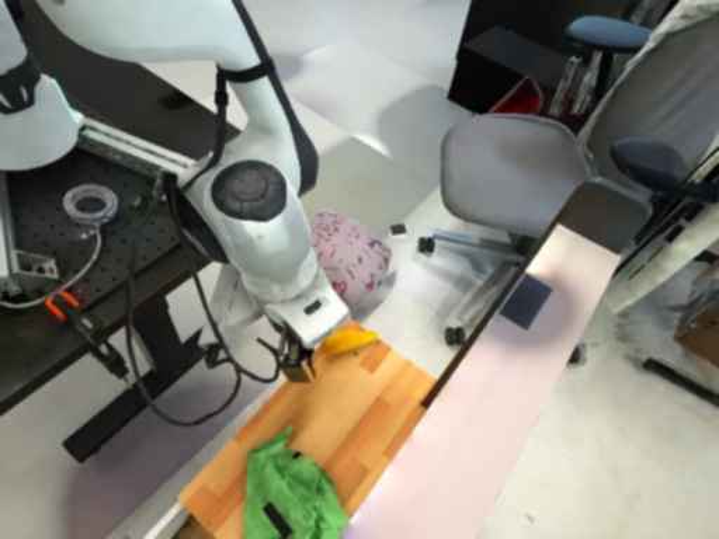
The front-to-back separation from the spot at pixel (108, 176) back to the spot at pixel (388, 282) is 0.87 m.
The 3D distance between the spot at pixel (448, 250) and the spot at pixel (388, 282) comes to 0.30 m.
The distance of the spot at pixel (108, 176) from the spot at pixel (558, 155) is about 1.20 m.
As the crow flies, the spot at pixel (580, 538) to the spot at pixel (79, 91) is 1.58 m.
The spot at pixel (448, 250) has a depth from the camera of 1.77 m.
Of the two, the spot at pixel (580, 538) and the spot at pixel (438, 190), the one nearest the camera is the spot at pixel (580, 538).
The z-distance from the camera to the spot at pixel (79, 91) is 0.91 m.
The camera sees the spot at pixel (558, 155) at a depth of 1.37 m.
